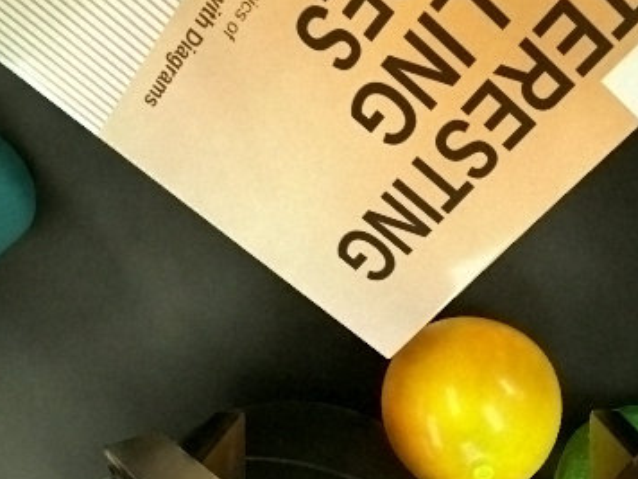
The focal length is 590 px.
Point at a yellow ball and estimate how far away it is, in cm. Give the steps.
Location: (474, 408)
Opposite edges: (382, 409), (560, 409)
Apparent size = 560 − 382 = 178 px
Physical size ≈ 6.9 cm
Distance = focal length × physical size / apparent size = 590 × 6.9 / 178 = 22.9 cm
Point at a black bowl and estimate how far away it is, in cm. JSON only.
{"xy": [362, 438], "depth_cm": 23.8}
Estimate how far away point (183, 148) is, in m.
0.194
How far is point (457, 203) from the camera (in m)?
0.193
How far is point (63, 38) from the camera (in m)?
0.183
